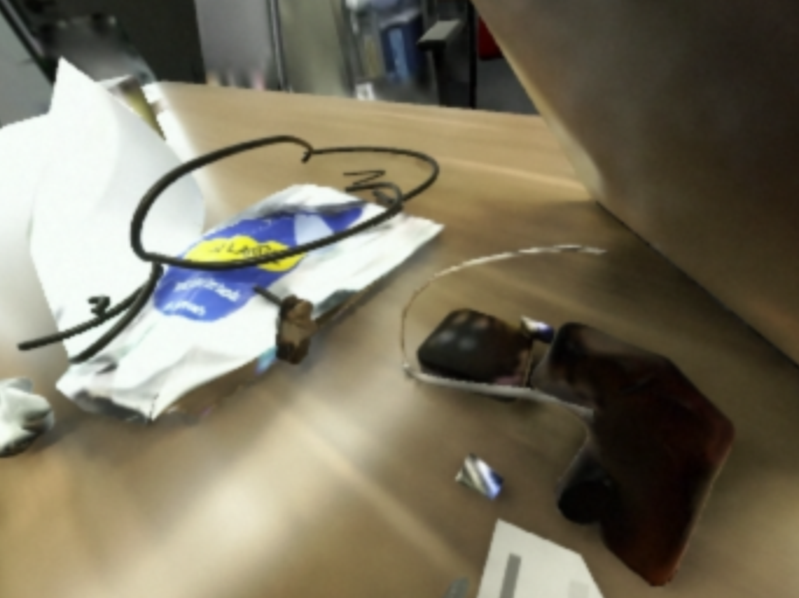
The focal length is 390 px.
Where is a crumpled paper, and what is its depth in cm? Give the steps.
Pixel: (24, 419)
Edge pixels: (0, 378), (24, 453)
Size in pixels = sqrt((24 - 0)**2 + (453 - 378)**2) = 79 px
Actual size ~ 4.6 cm
Depth = focal length * actual size / size in pixels = 390 * 4.6 / 79 = 22.7 cm
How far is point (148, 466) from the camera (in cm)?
21.7
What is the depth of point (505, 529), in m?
0.16
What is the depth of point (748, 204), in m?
0.12
